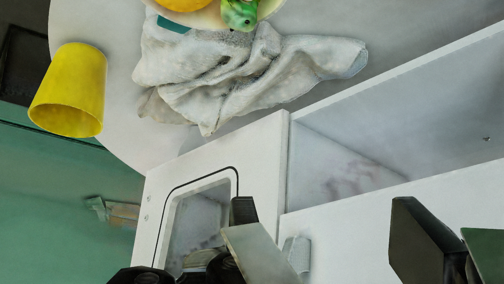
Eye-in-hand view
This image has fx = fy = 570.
How broad is the yellow container?
A. 4 cm
B. 7 cm
C. 11 cm
B. 7 cm

How far back from the lens is the white cloth?
A. 189 cm
B. 101 cm
C. 54 cm
D. 29 cm
C. 54 cm

Tell me the actual length of the yellow container.
A. 18 cm
B. 10 cm
C. 32 cm
D. 6 cm
B. 10 cm

